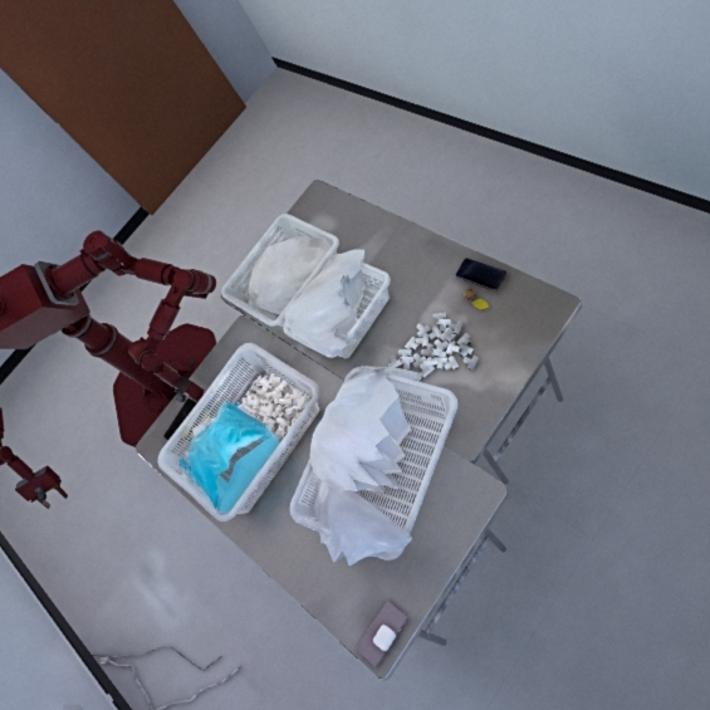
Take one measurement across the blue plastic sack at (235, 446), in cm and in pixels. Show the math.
Real size ~ 26.2 cm
Opposite edges: (201, 487), (258, 419)
Size in pixels = sqrt((258 - 201)**2 + (487 - 419)**2) = 89 px
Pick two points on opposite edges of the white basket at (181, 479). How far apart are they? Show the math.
Real size ~ 49.5 cm
Opposite edges: (192, 497), (291, 366)
Size in pixels = sqrt((291 - 192)**2 + (497 - 366)**2) = 164 px
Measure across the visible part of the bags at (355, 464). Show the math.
Real size ~ 25.7 cm
Opposite edges: (310, 462), (399, 467)
Size in pixels = sqrt((399 - 310)**2 + (467 - 462)**2) = 89 px
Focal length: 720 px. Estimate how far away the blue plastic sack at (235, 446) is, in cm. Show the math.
Depth = focal length * real size / size in pixels = 720 * 26.2 / 89 = 212.0 cm
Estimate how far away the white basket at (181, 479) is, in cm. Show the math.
Depth = focal length * real size / size in pixels = 720 * 49.5 / 164 = 217.3 cm
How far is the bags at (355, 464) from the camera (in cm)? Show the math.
Depth = focal length * real size / size in pixels = 720 * 25.7 / 89 = 207.9 cm
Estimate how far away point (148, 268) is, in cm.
235.1
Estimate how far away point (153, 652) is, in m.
2.928
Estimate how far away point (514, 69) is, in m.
3.042
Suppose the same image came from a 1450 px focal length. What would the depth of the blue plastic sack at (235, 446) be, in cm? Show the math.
Depth = focal length * real size / size in pixels = 1450 * 26.2 / 89 = 426.9 cm
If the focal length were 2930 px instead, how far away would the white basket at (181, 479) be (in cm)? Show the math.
Depth = focal length * real size / size in pixels = 2930 * 49.5 / 164 = 884.4 cm
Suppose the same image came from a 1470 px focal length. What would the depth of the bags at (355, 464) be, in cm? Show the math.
Depth = focal length * real size / size in pixels = 1470 * 25.7 / 89 = 424.5 cm
